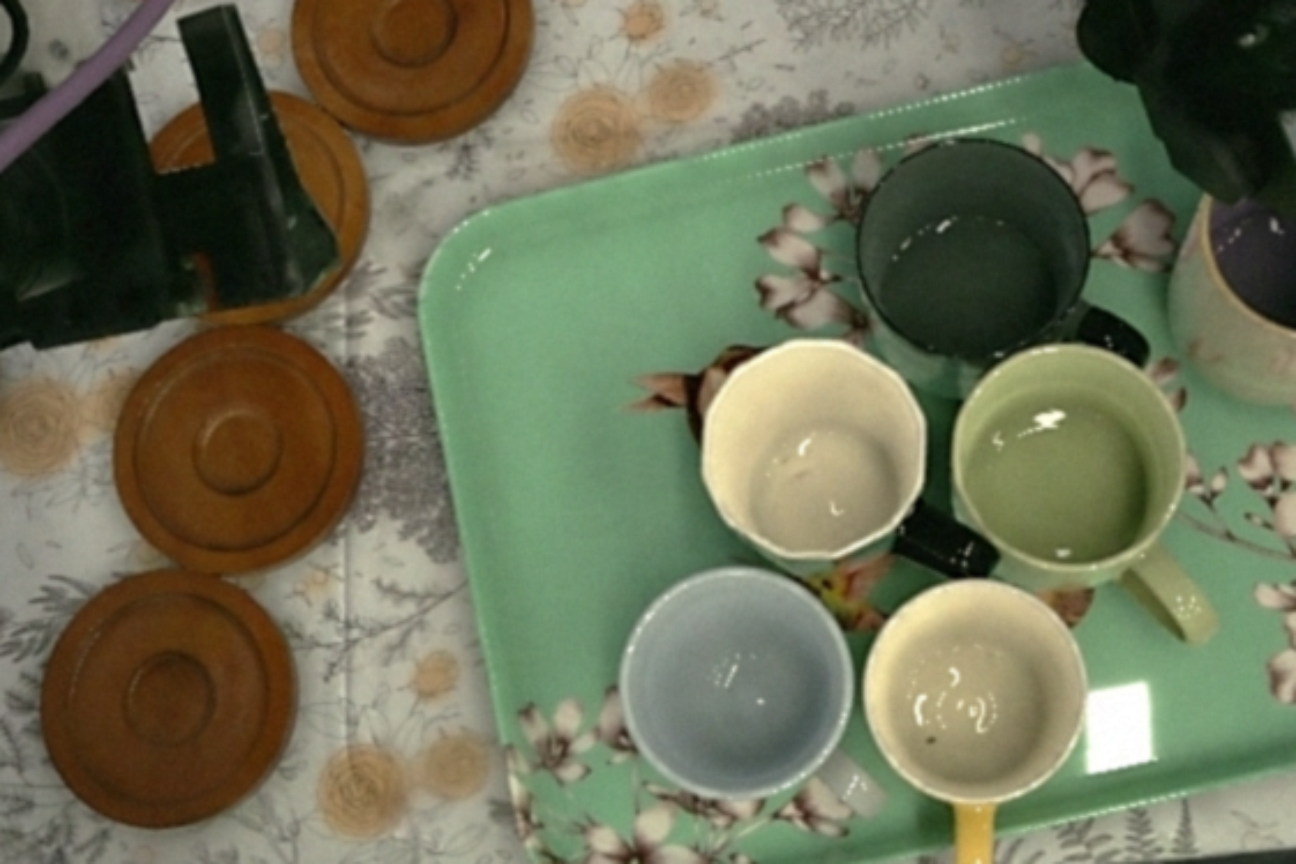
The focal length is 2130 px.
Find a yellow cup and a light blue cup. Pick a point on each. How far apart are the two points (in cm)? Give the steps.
Yellow cup: pixel (992, 696), depth ≈ 86.6 cm
Light blue cup: pixel (770, 671), depth ≈ 86.1 cm
Gap across the image ≈ 9.1 cm
Depth gap = 86.6 − 86.1 = 0.5 cm
Distance = √(gap across the image² + depth gap²) = √(9.1² + 0.5²) = 9.1 cm
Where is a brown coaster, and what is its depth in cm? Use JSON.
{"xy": [414, 49], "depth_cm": 95.8}
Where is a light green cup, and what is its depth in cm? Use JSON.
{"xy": [1049, 477], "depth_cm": 88.4}
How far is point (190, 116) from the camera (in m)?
0.956
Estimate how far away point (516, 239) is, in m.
0.935
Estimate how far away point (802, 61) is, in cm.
94.6
